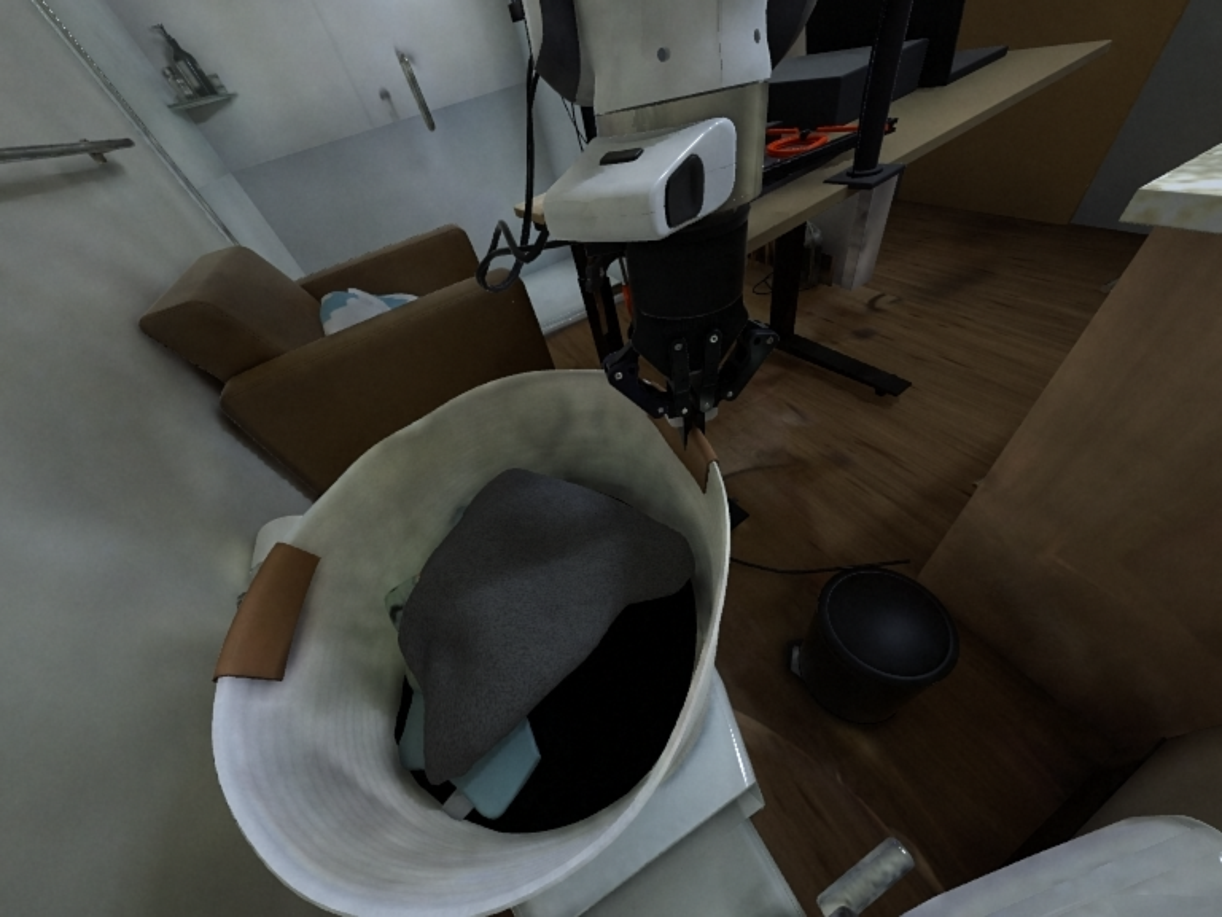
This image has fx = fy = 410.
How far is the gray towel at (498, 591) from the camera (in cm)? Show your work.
True size ≈ 16.5 cm
Edge pixels: (448, 533), (569, 673)
Size in the image = √((569 − 448)² + (673 − 533)²) = 185 px
Distance from the camera = focal length × true size ÷ size in the image = 410 × 16.5 ÷ 185 = 36.6 cm
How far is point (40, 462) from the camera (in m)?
0.527
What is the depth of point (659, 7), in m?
0.162
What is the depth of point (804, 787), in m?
0.778
